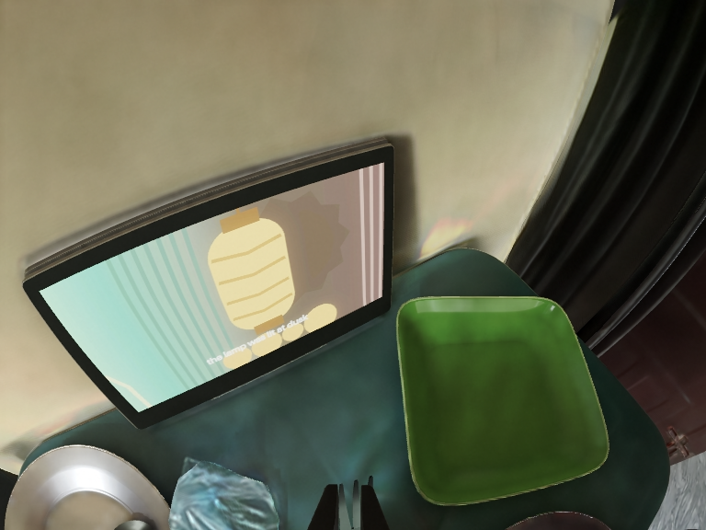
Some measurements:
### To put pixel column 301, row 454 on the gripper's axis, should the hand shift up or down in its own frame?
In the end effector's frame, the vertical direction toward pixel column 301, row 454 is down.

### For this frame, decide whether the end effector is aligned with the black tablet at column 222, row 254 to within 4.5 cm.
no

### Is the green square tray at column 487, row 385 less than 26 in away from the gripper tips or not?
yes

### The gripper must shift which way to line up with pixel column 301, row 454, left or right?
For pixel column 301, row 454, it's left.

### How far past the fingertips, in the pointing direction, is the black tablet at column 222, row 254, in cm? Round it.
14 cm in the pointing direction.

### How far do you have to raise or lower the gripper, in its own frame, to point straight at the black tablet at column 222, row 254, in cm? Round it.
Move the gripper 3 cm up.

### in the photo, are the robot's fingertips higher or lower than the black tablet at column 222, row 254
In the photo, the robot's fingertips appear lower than the black tablet at column 222, row 254.

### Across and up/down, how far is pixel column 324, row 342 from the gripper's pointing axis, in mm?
Aligning the claw with pixel column 324, row 342 in gripper coordinates takes 26 mm to the left and 86 mm down.

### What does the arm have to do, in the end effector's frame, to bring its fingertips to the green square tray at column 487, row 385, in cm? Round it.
Move 14 cm to the right, 14 cm down and 20 cm forward.

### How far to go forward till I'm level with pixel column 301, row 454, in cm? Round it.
Approximately 14 cm.

